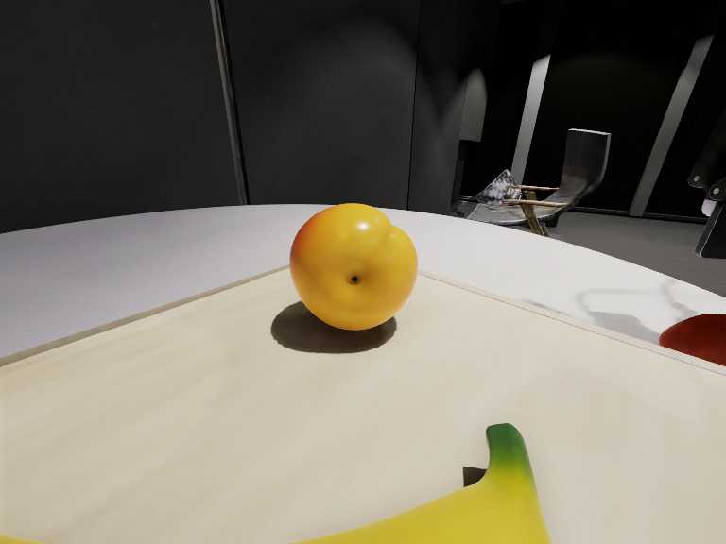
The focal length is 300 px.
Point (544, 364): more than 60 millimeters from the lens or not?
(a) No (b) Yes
b
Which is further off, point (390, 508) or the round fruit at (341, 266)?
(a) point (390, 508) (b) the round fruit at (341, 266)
b
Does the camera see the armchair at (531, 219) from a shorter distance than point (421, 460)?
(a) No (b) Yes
a
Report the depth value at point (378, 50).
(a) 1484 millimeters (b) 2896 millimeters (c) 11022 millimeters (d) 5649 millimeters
a
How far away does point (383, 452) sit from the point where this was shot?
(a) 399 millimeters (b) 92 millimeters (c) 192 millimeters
b
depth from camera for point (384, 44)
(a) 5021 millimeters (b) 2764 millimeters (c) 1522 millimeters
c
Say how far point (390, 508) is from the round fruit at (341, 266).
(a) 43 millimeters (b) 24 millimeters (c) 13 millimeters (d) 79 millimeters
d
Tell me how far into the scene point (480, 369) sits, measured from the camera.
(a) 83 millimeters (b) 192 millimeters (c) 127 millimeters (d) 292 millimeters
c
